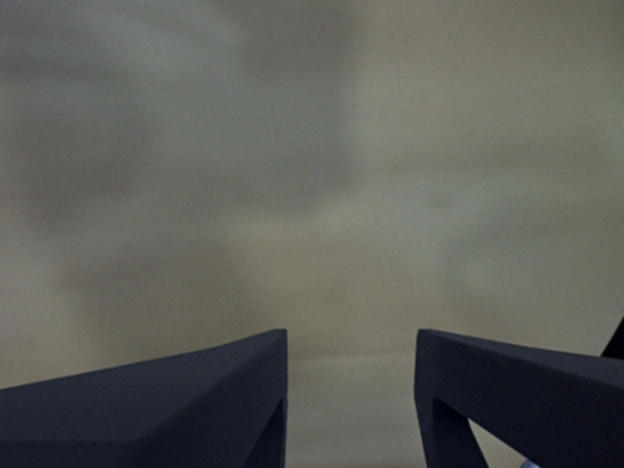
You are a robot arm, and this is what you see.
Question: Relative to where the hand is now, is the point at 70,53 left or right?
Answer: left

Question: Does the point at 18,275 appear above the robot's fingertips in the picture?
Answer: yes

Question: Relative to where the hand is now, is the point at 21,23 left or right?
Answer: left

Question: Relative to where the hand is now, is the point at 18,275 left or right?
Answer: left

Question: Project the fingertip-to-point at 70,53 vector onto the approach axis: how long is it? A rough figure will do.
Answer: 10 cm

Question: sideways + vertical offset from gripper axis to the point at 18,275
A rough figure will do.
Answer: left 12 cm, down 2 cm

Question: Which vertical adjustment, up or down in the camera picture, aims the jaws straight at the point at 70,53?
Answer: up

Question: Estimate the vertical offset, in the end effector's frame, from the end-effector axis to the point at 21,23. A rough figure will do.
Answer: up 7 cm

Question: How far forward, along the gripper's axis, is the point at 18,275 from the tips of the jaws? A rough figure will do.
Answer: 10 cm

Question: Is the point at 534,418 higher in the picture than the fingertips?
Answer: no

